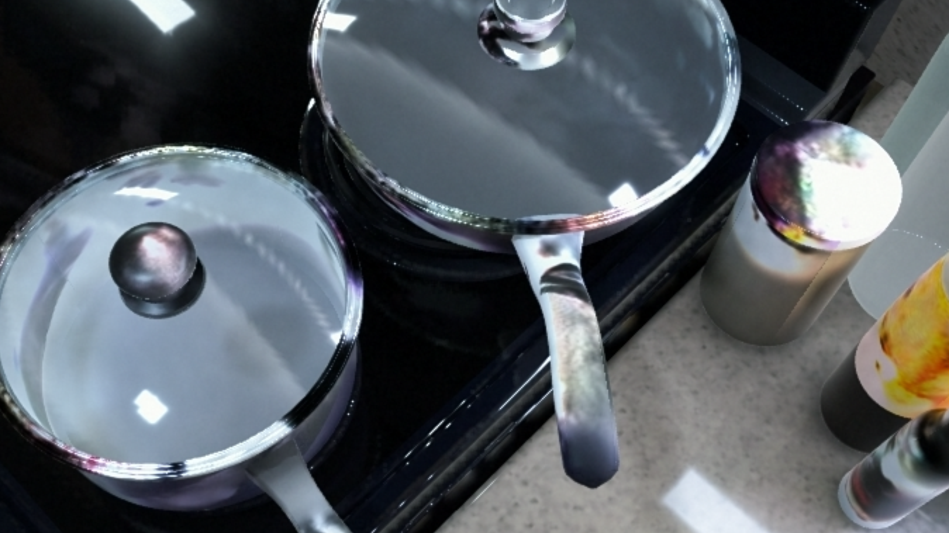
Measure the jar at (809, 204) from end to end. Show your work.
True size ≈ 15.3 cm
Edge pixels: (717, 326), (864, 133)
Size in pixels = sqrt((864 - 717)^2 + (326 - 133)^2) = 243 px
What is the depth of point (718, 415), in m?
0.661
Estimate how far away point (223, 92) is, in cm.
71.1
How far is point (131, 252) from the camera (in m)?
0.481
